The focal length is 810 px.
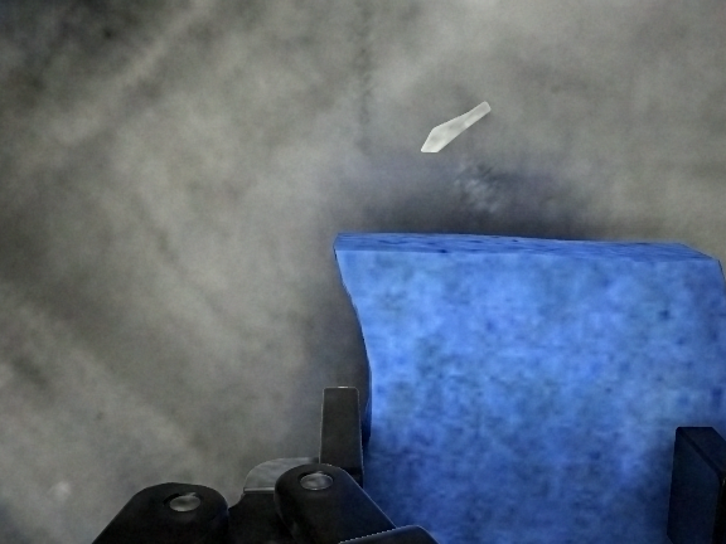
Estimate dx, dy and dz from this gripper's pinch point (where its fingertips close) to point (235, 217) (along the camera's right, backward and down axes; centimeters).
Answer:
(-5.6, -1.3, -4.5)

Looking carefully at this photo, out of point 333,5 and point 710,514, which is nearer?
point 710,514

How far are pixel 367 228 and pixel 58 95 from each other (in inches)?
2.88

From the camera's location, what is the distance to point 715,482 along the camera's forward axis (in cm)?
13.0

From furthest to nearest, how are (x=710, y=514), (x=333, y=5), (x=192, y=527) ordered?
(x=333, y=5) → (x=710, y=514) → (x=192, y=527)

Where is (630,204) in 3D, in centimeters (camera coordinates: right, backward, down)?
(6.1, -18.4, -1.5)

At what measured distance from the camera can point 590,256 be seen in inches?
5.58

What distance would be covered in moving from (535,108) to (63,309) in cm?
11.7

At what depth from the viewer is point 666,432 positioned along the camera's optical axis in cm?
14.6

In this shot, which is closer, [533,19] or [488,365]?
[488,365]

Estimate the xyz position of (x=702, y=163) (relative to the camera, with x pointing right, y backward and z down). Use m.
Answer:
(0.077, -0.182, -0.025)

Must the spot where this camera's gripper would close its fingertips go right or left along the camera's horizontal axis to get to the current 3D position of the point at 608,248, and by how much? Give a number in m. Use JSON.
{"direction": "right", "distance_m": 0.019}

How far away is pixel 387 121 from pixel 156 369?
3.14 inches

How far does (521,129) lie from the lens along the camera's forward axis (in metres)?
0.180

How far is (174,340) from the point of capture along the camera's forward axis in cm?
19.0

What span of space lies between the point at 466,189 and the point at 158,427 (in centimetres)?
9.3

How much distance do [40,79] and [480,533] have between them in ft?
0.424

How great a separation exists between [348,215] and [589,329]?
0.064 metres

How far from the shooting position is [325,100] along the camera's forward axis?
0.177 meters

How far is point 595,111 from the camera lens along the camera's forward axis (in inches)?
7.05

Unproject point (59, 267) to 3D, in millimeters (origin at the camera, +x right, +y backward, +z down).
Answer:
(-70, -186, -1)

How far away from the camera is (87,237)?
18.4 centimetres

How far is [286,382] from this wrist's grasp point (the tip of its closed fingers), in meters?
0.051

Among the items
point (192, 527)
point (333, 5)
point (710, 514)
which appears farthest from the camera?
point (333, 5)

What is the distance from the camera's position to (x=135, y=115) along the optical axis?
0.177m

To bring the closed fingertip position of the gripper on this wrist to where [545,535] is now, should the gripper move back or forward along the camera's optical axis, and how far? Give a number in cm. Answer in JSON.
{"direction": "back", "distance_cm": 2.1}
